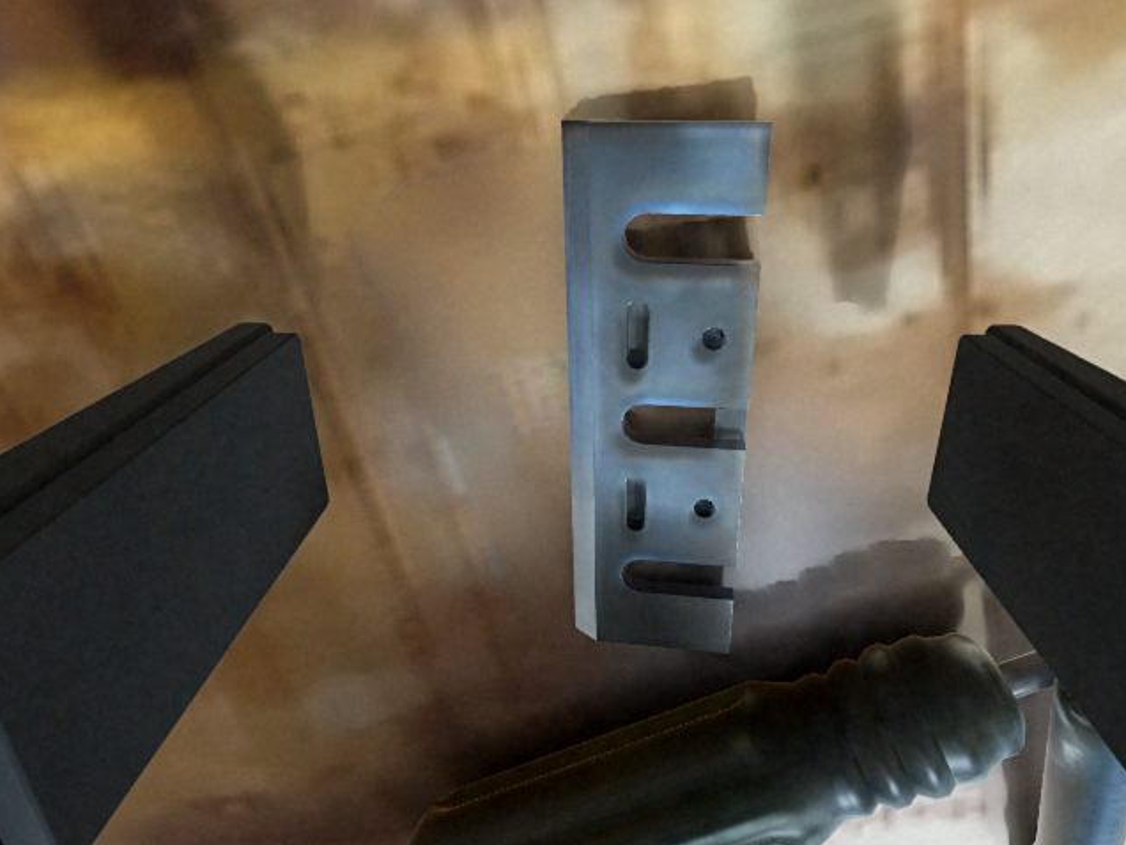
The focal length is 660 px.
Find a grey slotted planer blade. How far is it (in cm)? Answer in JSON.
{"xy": [625, 165], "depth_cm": 8.3}
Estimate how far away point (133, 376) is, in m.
0.097
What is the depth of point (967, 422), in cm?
7.0
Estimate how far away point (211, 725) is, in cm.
12.2
